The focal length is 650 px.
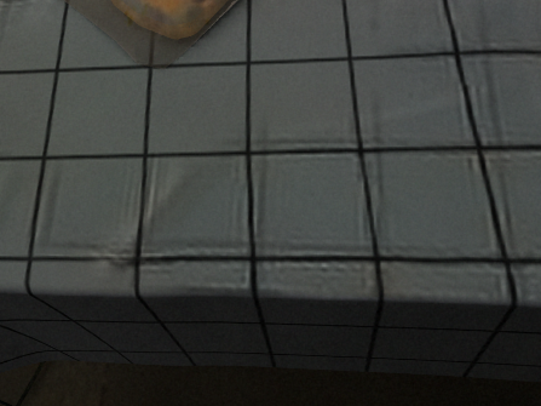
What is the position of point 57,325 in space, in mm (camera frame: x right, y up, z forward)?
(-121, -70, 361)

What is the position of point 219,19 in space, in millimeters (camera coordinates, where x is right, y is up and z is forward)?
(-31, 108, 384)

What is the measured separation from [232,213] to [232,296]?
42 millimetres

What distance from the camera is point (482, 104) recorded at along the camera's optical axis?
1.163 ft

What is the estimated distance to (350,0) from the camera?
387 millimetres

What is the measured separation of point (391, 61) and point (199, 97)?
0.107 meters

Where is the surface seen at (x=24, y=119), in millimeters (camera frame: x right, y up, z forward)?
(-140, 48, 357)

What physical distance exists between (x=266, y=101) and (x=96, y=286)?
13.5 cm

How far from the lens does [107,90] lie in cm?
36.4

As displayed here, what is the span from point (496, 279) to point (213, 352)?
0.172 metres

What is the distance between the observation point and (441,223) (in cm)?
32.6

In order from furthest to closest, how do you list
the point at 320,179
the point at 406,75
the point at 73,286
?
the point at 406,75
the point at 320,179
the point at 73,286

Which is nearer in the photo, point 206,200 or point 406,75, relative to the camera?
point 206,200

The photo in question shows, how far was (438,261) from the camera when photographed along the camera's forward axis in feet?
1.044

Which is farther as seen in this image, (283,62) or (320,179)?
(283,62)

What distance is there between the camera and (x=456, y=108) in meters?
0.354

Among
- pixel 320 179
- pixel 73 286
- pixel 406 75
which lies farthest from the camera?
pixel 406 75

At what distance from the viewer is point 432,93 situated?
1.174ft

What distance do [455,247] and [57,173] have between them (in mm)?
206

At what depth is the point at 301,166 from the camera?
1.119ft

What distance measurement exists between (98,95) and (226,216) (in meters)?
0.107

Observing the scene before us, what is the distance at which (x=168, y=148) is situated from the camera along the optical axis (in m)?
0.347
